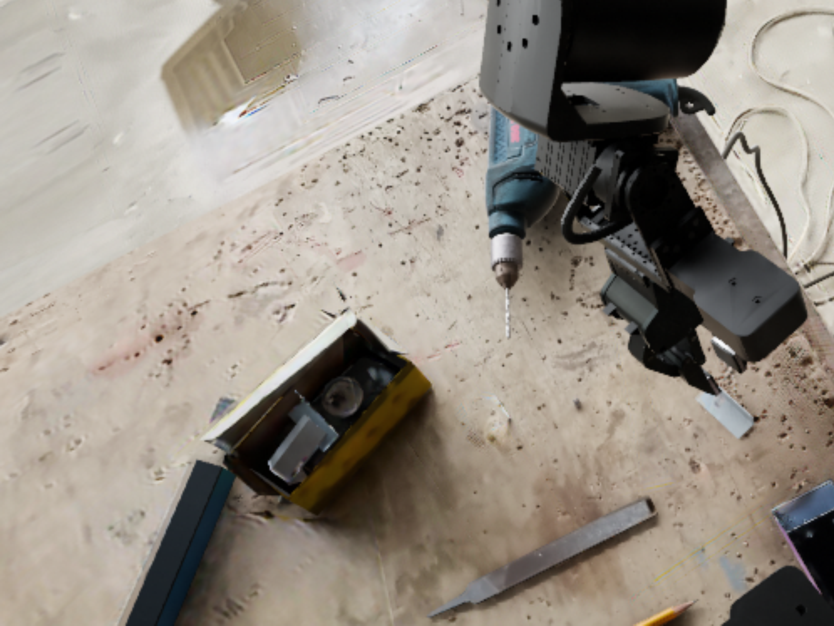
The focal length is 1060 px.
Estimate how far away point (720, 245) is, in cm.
61.9
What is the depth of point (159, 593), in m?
0.835
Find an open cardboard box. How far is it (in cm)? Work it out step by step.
Location: (386, 384)
Endpoints: (249, 486), (394, 341)
Apparent size = √((394 - 249)² + (486 - 341)²) = 205 px
Real size ≈ 15.6 cm
Depth = focal length · real size / apparent size = 1060 · 15.6 / 205 = 80.7 cm
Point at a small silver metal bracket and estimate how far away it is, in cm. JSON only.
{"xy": [732, 417], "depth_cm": 81.8}
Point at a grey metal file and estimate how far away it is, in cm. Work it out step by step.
Location: (481, 588)
Endpoints: (427, 617), (652, 504)
Apparent size = √((652 - 427)² + (617 - 504)²) = 252 px
Real size ≈ 19.2 cm
Depth = focal length · real size / apparent size = 1060 · 19.2 / 252 = 80.8 cm
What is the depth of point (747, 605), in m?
0.571
